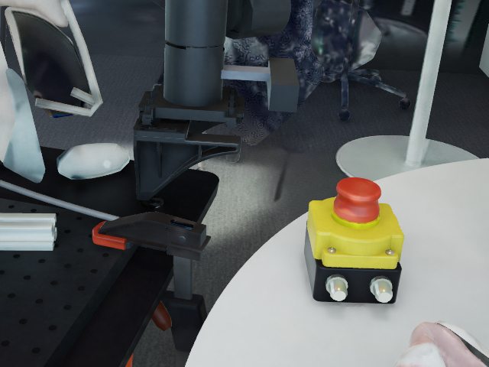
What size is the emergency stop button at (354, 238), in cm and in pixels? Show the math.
True size: about 10.5 cm
Edge pixels: (352, 302), (356, 177)
Size in pixels = sqrt((356 - 352)^2 + (302 - 177)^2) = 125 px
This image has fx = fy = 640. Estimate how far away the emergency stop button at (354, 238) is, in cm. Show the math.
Depth = focal length * true size / size in pixels = 640 * 10.5 / 125 = 53.8 cm
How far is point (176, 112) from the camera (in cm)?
59.1
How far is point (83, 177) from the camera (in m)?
0.709
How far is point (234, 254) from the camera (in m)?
2.093
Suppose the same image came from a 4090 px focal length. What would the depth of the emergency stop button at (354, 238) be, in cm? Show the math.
Depth = focal length * true size / size in pixels = 4090 * 10.5 / 125 = 343.6 cm
